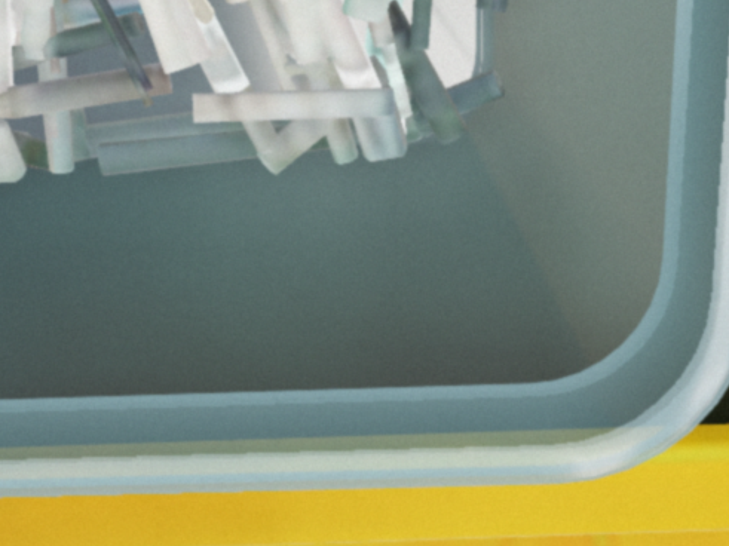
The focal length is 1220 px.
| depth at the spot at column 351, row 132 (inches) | 6 |
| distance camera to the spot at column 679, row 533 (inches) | 7 |
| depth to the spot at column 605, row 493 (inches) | 6 |
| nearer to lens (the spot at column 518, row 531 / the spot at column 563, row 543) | spot at column 518, row 531 |
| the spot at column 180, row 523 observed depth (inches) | 6 |
